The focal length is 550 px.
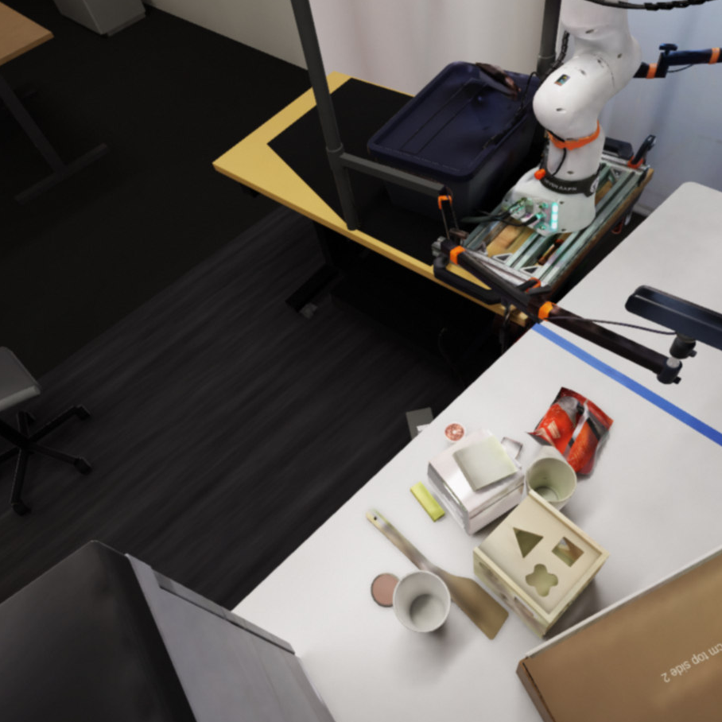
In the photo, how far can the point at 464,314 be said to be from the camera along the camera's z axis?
198.2 cm

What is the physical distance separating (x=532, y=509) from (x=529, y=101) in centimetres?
102.7

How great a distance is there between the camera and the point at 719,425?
104.6 cm

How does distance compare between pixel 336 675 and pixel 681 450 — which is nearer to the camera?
pixel 336 675

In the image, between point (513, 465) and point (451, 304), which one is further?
point (451, 304)

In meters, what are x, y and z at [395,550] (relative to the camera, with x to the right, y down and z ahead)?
(0.064, 0.351, 1.013)

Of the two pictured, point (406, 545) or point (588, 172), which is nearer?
point (406, 545)

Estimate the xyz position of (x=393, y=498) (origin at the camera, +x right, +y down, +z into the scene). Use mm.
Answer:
(63, 268, 1071)

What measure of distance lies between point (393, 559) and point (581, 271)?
0.950 metres

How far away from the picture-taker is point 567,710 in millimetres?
722

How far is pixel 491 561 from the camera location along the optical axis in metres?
0.839

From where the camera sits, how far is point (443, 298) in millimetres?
2040

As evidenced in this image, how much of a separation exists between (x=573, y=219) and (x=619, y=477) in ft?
2.014

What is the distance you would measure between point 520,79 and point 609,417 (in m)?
0.925

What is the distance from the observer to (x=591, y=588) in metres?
0.925

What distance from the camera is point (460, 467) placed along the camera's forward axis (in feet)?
3.051

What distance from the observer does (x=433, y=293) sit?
2.062m
